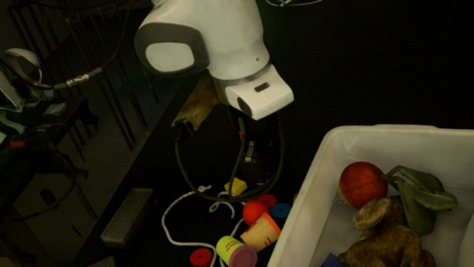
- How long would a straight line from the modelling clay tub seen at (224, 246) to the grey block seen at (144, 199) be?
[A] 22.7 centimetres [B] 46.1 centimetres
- [A]
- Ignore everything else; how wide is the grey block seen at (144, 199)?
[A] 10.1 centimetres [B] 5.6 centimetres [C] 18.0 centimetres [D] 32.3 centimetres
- [B]
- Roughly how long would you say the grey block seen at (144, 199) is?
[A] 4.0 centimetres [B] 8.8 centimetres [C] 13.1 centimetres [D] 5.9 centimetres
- [C]
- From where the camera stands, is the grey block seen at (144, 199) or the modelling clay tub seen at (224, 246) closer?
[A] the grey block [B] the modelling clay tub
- [B]
